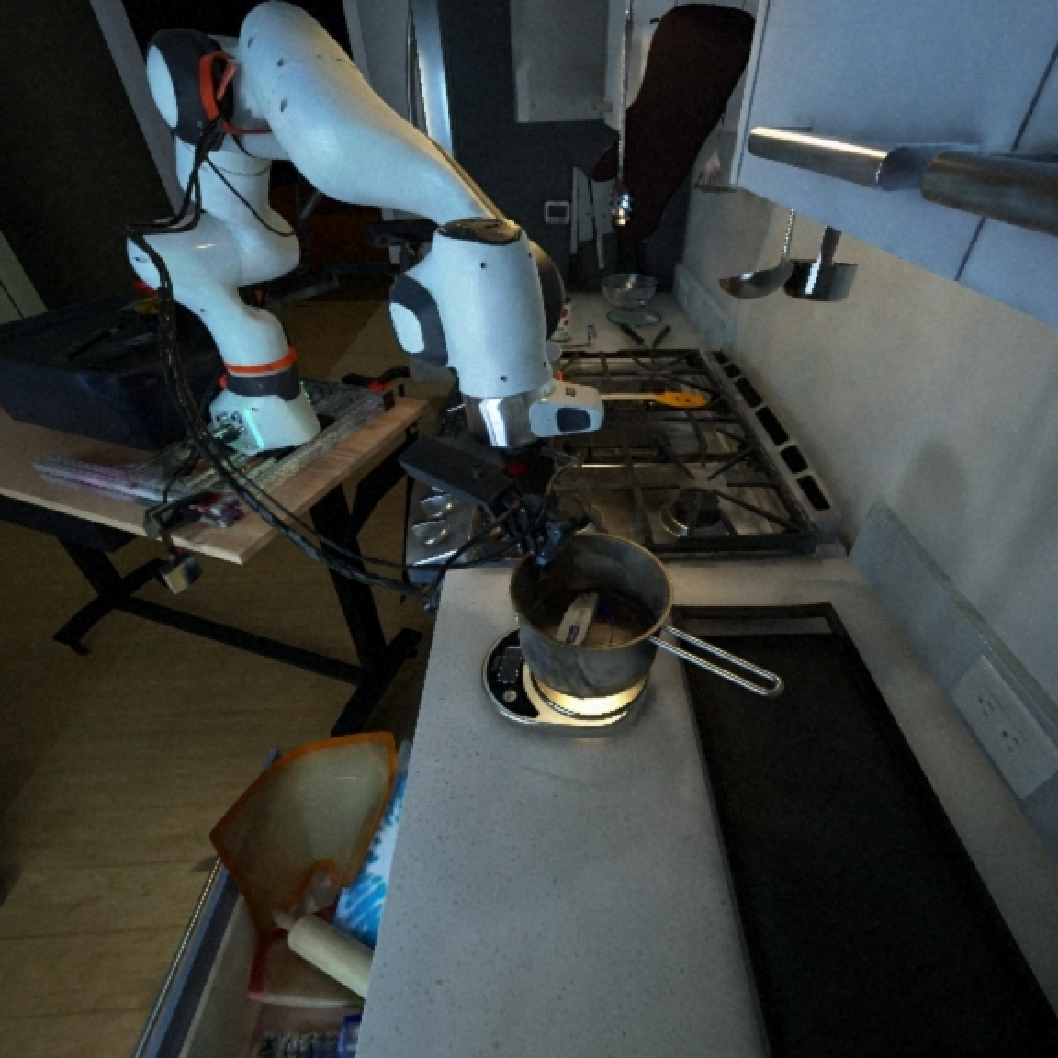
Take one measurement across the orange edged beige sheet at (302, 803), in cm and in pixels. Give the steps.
True size ~ 28.1 cm
Edges: (275, 761), (353, 881)
Size in the image = sqrt((353 - 275)**2 + (881 - 761)**2) = 143 px
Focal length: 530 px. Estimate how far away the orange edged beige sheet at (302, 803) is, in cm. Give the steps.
Depth = focal length * true size / size in the image = 530 * 28.1 / 143 = 104.1 cm
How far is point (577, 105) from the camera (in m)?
1.556
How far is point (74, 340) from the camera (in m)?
1.056
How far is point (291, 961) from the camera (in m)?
0.965
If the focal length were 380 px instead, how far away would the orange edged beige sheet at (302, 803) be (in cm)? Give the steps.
Depth = focal length * true size / size in the image = 380 * 28.1 / 143 = 74.7 cm
